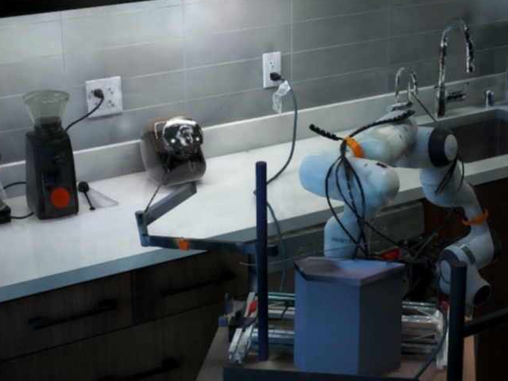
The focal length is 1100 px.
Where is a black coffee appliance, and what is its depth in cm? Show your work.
Pixel: (44, 158)
Opposite edges: (43, 102), (54, 219)
Size in pixels = sqrt((54 - 43)^2 + (219 - 102)^2) = 118 px
Physical size: about 33.4 cm
Depth = focal length * physical size / size in pixels = 1100 * 33.4 / 118 = 311.4 cm
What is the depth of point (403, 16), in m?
3.88
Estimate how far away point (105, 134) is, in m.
3.41
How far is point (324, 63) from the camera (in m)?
3.76
